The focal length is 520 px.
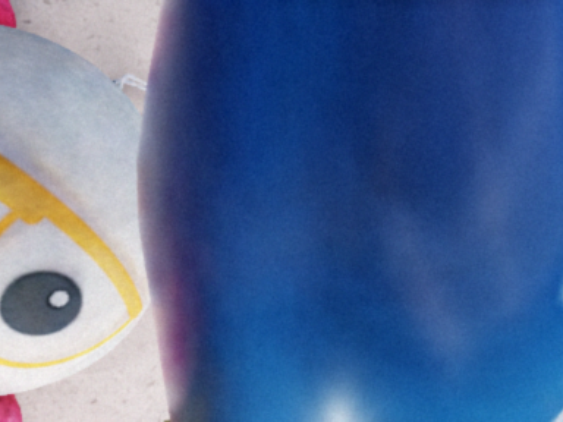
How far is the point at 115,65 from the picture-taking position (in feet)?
0.731

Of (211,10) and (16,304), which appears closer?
(211,10)

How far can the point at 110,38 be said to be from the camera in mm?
222

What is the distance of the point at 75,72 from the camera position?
0.525 ft

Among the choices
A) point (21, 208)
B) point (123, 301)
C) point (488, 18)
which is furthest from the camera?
point (123, 301)

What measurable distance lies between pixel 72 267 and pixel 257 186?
13.1 cm

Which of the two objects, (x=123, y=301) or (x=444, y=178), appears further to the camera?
(x=123, y=301)

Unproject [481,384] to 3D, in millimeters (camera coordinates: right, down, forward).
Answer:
(14, 12, 35)

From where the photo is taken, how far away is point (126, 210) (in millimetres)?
160

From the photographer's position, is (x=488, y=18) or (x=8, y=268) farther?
(x=8, y=268)

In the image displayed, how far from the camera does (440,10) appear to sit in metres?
0.028

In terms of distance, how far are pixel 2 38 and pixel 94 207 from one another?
0.054 m

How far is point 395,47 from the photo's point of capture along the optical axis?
0.029 meters

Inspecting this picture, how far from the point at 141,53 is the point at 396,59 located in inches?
8.51

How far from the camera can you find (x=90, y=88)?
16.1cm

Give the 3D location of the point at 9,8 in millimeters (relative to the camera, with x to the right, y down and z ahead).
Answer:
(-91, -68, 181)

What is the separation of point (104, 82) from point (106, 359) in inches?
4.79

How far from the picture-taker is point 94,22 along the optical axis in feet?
0.719

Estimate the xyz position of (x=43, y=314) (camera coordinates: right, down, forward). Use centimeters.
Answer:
(-6.6, 2.9, 14.9)

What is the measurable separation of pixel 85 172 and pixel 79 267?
2.7 centimetres

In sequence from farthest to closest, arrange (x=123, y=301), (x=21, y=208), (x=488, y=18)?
(x=123, y=301), (x=21, y=208), (x=488, y=18)

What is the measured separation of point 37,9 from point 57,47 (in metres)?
0.061

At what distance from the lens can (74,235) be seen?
148 mm
